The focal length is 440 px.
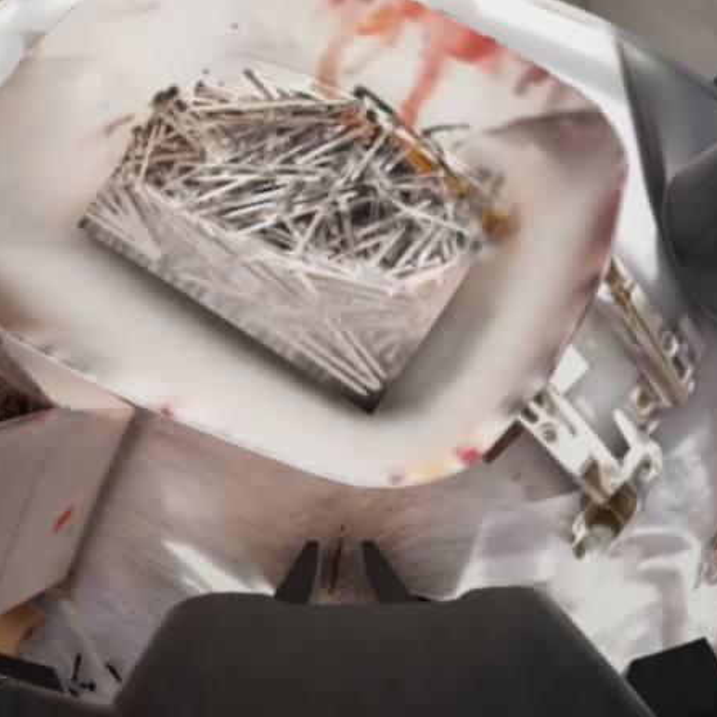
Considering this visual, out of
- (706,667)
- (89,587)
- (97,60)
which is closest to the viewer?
(706,667)

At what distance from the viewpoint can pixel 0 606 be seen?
0.093 m

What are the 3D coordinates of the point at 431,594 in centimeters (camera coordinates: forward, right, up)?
(15.2, 3.0, -9.0)

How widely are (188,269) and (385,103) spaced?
101 mm

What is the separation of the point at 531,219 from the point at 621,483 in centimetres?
10.7

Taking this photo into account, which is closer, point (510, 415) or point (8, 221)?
point (510, 415)

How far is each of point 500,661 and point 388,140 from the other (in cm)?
16.8

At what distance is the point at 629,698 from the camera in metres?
0.021

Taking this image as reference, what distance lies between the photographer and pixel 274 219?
5.49 inches

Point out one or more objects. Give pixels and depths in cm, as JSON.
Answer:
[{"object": "metal hinge", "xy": [624, 492], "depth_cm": 15.0}, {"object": "silver nails", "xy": [270, 190], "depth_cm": 14.5}]

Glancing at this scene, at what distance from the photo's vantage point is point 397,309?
148mm

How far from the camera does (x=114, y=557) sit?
0.145 m

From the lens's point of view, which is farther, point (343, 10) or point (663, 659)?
point (343, 10)

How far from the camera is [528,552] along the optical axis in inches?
6.09

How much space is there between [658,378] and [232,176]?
0.179m

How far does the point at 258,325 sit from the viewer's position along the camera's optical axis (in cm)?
14.7

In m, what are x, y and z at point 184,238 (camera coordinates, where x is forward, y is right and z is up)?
(0.146, -0.061, 0.045)

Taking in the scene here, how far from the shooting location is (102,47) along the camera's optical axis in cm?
11.0
